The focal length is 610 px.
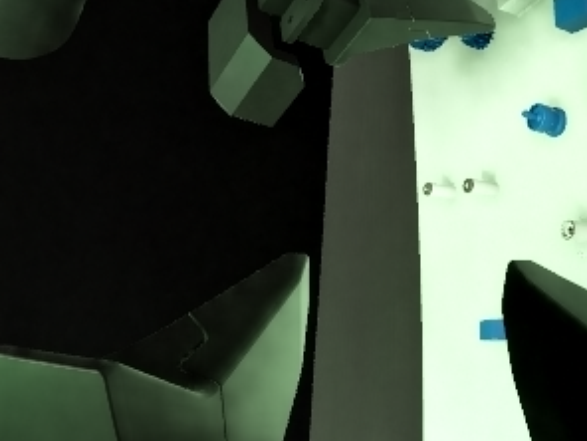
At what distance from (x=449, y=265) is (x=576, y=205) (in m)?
0.102

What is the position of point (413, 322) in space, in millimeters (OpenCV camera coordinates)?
(76, 66, 385)

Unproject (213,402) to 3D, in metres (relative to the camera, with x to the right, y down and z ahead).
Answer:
(-0.008, 0.018, 0.059)

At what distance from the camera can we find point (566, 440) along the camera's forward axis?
7.6 centimetres

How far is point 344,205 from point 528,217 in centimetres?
23.4

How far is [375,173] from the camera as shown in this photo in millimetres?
463

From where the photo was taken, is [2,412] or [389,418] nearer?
[2,412]

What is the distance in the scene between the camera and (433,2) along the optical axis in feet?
0.742

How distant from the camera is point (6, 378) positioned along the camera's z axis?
0.039 meters

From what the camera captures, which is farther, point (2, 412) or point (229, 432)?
point (229, 432)

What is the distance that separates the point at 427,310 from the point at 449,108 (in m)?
0.124

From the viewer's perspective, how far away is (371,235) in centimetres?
45.6

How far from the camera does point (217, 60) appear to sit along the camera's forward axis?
236mm

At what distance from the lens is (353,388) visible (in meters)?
0.448

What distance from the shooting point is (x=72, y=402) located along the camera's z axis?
39mm

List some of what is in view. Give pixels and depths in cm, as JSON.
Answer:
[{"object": "small blue block", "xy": [586, 4], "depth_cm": 24.1}]

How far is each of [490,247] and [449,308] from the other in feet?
0.158
